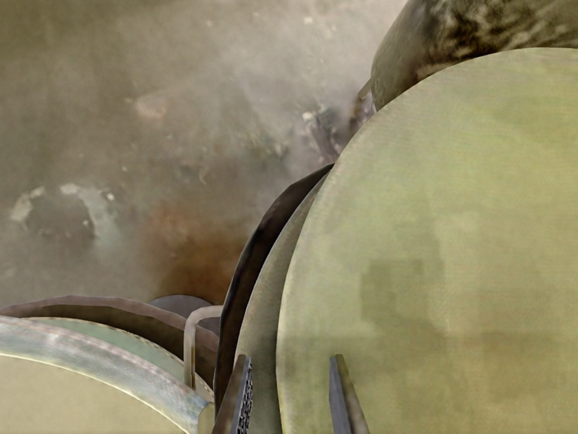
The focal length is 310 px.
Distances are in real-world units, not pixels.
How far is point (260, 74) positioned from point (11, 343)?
3.109ft

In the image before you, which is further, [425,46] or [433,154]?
[425,46]

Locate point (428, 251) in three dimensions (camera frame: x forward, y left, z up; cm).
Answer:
(17.3, -7.8, -1.9)

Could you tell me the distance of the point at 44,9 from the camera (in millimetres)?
935

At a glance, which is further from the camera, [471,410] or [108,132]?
[108,132]

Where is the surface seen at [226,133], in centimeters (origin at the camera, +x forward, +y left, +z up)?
(96.4, 19.4, 25.7)

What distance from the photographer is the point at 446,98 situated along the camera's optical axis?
193 mm

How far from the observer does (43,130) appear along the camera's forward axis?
2.974ft

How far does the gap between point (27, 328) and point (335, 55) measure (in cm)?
106.5

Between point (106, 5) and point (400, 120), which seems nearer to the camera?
point (400, 120)

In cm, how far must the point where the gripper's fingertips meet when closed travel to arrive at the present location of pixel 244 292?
6.0

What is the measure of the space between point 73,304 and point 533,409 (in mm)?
440

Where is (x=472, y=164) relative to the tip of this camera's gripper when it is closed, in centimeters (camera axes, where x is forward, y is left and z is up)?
(2.9, -10.7, 11.1)

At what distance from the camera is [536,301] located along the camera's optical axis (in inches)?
6.82

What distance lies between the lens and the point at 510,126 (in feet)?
0.624

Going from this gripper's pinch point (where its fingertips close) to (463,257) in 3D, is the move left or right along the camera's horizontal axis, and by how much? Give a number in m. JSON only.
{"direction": "right", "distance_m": 0.096}

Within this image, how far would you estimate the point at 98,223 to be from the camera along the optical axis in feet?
2.963

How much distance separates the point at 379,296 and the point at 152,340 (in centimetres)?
34.2

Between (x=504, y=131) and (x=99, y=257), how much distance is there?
3.253 feet

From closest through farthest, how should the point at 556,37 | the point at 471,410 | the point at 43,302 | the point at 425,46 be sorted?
the point at 471,410
the point at 556,37
the point at 43,302
the point at 425,46

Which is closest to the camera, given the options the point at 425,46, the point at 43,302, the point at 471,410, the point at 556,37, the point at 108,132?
the point at 471,410

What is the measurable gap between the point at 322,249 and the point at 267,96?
912mm

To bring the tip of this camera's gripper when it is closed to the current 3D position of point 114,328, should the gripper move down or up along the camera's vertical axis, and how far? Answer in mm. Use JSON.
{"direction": "down", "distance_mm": 48}

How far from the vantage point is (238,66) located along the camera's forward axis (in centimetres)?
98.5

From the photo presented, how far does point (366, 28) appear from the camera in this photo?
1.048m

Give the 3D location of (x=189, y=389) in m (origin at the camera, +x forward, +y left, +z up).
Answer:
(0.240, 0.076, -0.132)

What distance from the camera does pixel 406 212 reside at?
0.176 m
